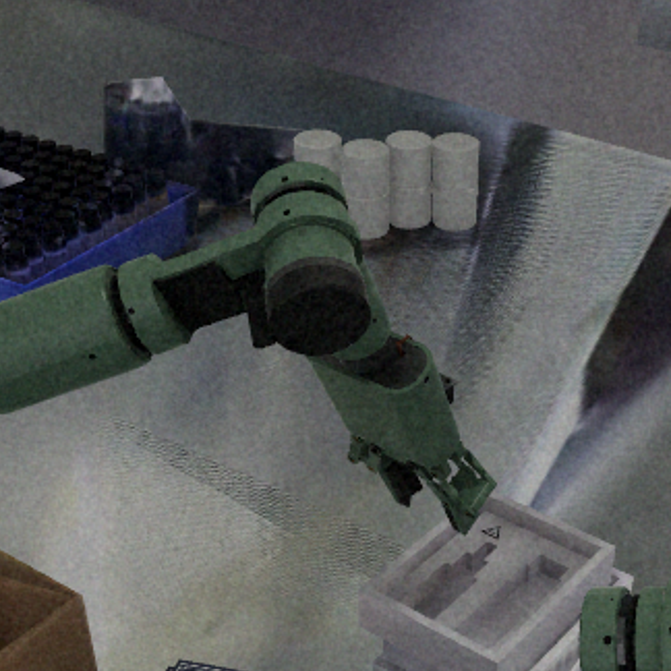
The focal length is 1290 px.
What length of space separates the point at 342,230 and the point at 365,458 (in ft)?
1.014

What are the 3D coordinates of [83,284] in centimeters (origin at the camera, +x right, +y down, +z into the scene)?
(-14.0, -2.7, 75.5)

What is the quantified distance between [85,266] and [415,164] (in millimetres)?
533

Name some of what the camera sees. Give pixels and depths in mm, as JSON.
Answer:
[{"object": "white tray", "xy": [512, 593], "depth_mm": 1045}]

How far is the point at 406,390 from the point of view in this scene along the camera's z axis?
0.847m

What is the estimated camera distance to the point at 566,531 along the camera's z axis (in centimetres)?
105.6

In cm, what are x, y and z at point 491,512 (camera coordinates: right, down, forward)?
(13.5, 15.3, 110.7)

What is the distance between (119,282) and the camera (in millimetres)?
752

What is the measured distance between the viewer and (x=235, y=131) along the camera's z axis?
85.47 inches

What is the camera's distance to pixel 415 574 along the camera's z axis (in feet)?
3.416

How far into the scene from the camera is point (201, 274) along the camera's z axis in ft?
2.453

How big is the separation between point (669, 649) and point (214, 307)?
1.120 feet

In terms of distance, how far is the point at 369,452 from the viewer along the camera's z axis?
3.197 ft

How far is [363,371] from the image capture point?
866mm
